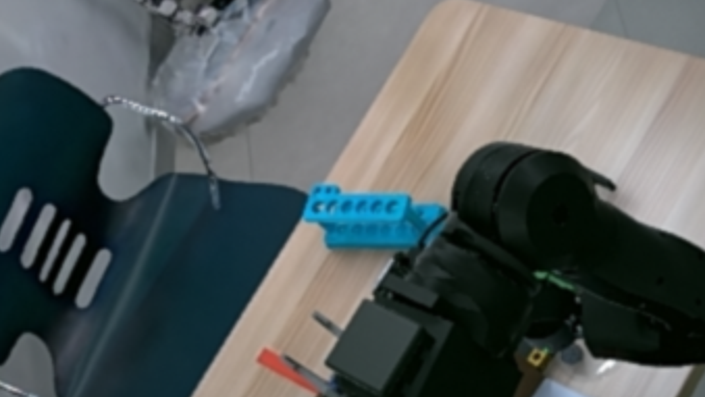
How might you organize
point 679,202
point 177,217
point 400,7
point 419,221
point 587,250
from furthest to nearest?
1. point 400,7
2. point 177,217
3. point 419,221
4. point 679,202
5. point 587,250

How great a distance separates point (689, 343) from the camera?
59.61 inches

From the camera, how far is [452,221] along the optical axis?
1.402 metres

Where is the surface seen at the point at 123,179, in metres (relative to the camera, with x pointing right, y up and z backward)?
(-0.451, 0.036, -3.406)

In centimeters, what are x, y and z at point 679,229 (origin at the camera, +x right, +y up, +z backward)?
(35.3, -3.3, -190.8)

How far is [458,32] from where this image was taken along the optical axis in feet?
7.344

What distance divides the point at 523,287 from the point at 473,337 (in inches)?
2.31

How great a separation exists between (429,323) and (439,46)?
939 millimetres

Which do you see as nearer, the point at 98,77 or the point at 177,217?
the point at 177,217

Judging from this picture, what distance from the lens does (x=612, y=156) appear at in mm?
2006

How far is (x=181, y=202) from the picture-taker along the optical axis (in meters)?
2.836

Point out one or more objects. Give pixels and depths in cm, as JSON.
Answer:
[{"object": "blue test tube rack", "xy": [344, 225], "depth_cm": 216.4}]

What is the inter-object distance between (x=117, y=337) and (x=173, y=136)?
90.3 centimetres

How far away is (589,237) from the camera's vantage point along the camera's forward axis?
4.606ft

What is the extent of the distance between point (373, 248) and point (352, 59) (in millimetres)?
1359

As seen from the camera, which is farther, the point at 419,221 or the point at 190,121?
the point at 190,121

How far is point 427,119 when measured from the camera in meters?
2.193

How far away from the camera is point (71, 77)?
3363 millimetres
